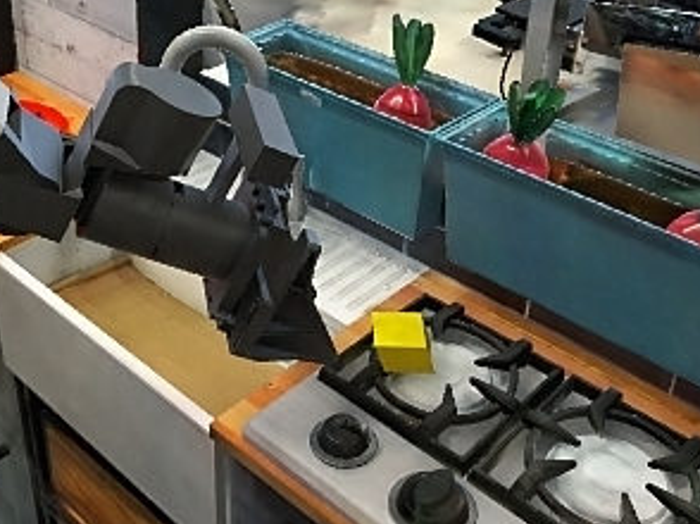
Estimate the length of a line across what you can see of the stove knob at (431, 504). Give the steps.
Real span ≈ 4.7 cm
Edges: (402, 519), (463, 489)
Span in the image = √((463 - 402)² + (519 - 489)²) = 68 px
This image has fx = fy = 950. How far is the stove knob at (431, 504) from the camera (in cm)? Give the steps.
Distance from the camera = focal length · real span / span in the image = 950 · 4.7 / 68 = 65.7 cm
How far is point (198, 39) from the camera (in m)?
0.85
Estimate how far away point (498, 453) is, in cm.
67.2
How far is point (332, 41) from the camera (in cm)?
95.8
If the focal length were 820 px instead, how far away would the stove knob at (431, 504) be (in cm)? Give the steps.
Distance from the camera = focal length · real span / span in the image = 820 · 4.7 / 68 = 56.7 cm
